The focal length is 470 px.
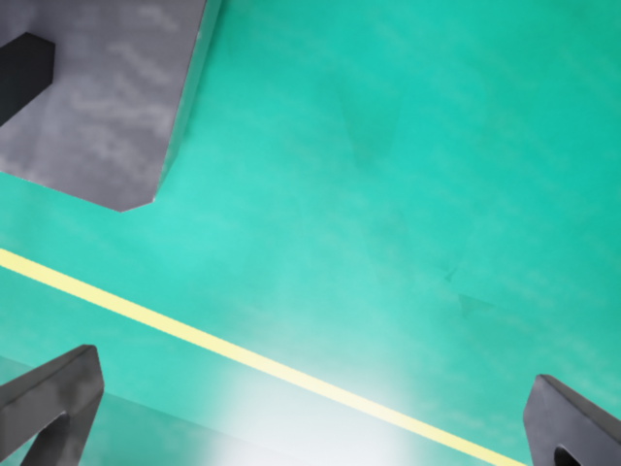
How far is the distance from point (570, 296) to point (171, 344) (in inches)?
55.91

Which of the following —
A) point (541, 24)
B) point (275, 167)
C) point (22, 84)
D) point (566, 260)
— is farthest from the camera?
point (566, 260)

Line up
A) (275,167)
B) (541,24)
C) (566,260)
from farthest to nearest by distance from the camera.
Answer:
(566,260), (275,167), (541,24)

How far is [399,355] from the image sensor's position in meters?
1.788

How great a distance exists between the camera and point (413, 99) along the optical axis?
1141 millimetres

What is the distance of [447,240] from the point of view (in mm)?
1415

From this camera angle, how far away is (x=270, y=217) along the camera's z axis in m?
1.397

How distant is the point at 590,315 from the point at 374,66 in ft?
3.744

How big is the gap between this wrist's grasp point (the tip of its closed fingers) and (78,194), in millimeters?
1096

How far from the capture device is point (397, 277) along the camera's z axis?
152.4 centimetres

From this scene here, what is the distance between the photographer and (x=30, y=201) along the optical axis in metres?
1.406

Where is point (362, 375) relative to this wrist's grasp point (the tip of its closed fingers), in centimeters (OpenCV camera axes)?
(20.5, 52.9, 177.1)

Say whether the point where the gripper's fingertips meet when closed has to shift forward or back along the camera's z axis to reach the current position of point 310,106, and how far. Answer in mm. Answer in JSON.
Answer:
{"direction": "forward", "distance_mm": 1057}

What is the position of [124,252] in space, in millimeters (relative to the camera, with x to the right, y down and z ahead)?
(-596, 64, 1521)

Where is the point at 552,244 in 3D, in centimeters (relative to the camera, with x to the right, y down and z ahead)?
(71.6, 3.3, 140.3)

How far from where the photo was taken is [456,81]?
1107 mm

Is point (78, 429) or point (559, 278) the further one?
point (559, 278)

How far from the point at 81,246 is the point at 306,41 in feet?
3.183

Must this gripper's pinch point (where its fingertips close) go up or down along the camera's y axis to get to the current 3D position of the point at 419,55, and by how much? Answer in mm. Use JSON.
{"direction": "up", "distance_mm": 435}

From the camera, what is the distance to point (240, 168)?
50.90 inches

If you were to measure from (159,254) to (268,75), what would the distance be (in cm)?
70.6

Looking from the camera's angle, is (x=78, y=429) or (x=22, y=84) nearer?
(x=78, y=429)

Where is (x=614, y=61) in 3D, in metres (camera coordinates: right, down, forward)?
(0.679, -0.382, 1.060)

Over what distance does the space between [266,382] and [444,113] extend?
4.277 feet

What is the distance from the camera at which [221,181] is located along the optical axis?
132.3 centimetres

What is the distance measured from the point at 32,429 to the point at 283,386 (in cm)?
197.3

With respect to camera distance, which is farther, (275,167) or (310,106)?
(275,167)
